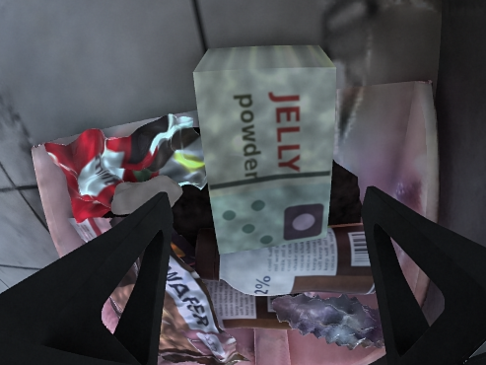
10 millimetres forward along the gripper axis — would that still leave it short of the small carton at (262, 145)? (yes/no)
yes
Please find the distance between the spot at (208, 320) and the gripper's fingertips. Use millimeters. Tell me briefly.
Roughly 144 millimetres.
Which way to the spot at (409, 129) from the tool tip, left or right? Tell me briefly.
Should be right.
